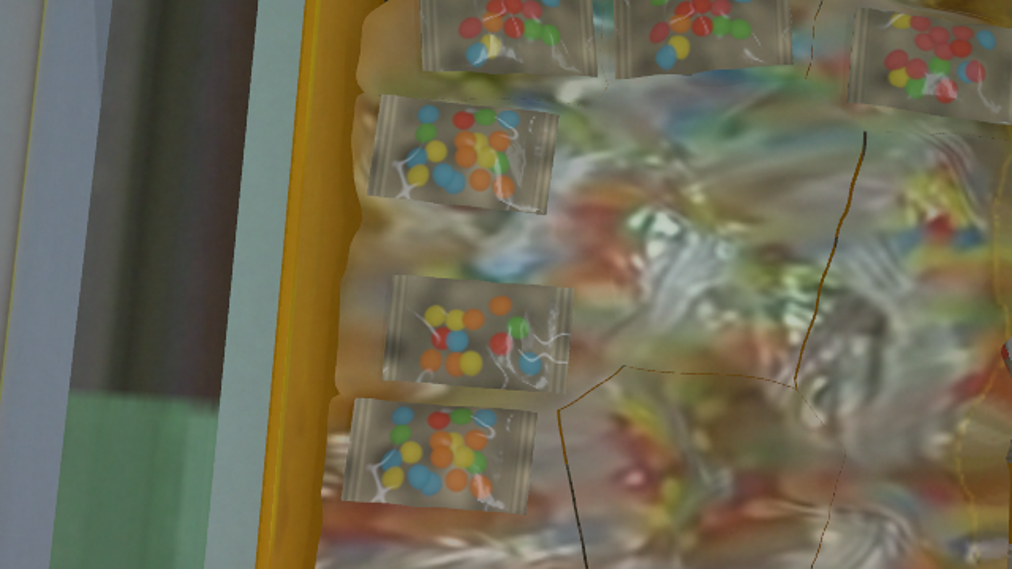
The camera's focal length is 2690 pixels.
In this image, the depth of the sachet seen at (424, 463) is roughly 45.9cm.
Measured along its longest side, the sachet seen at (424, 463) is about 3.2cm.
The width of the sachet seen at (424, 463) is 1.8cm.
